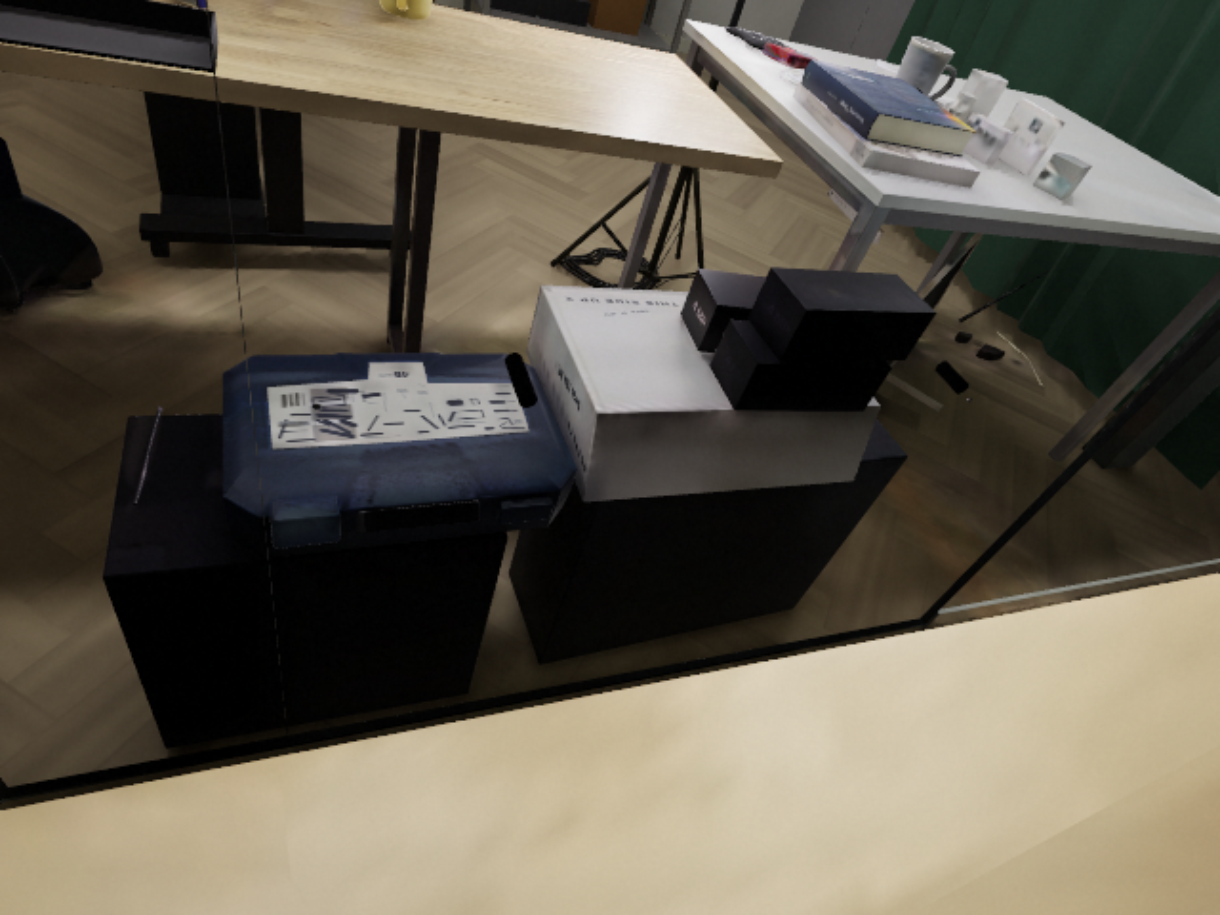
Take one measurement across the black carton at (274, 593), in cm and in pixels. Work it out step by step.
Real size ≈ 44.5 cm
Edge pixels: (104, 567), (485, 627)
Apparent size = sqrt((485 - 104)^2 + (627 - 567)^2) = 386 px
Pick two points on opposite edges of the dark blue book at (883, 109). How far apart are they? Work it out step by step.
Real size ≈ 28.5 cm
Edge pixels: (810, 93), (973, 129)
Apparent size = sqrt((973 - 810)^2 + (129 - 93)^2) = 167 px
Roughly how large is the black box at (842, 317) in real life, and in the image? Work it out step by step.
Real size ≈ 22.6 cm
Edge pixels: (749, 312), (930, 322)
Apparent size = sqrt((930 - 749)^2 + (322 - 312)^2) = 181 px
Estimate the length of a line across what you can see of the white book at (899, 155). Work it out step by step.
Real size ≈ 31.5 cm
Edge pixels: (806, 112), (968, 188)
Apparent size = sqrt((968 - 806)^2 + (188 - 112)^2) = 179 px
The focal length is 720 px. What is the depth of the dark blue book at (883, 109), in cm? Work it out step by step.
Depth = focal length * real size / apparent size = 720 * 28.5 / 167 = 122.9 cm
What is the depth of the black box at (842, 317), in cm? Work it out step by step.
Depth = focal length * real size / apparent size = 720 * 22.6 / 181 = 89.9 cm
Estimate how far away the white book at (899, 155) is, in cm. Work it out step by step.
Depth = focal length * real size / apparent size = 720 * 31.5 / 179 = 126.7 cm
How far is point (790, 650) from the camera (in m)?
1.326
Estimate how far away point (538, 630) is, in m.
1.183
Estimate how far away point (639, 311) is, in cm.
101.1
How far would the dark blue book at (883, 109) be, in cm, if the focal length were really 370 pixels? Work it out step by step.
Depth = focal length * real size / apparent size = 370 * 28.5 / 167 = 63.1 cm
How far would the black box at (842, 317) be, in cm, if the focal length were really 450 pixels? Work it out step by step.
Depth = focal length * real size / apparent size = 450 * 22.6 / 181 = 56.2 cm
